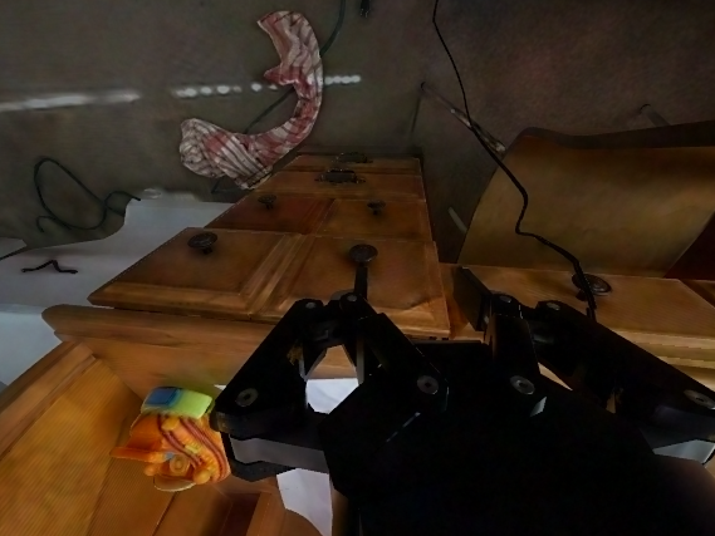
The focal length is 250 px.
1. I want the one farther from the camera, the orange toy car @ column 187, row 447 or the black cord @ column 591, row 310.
The orange toy car
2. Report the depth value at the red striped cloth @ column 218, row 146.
79.1 cm
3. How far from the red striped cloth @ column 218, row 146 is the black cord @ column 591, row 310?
95.6 cm
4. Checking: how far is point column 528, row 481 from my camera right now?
3.7 cm
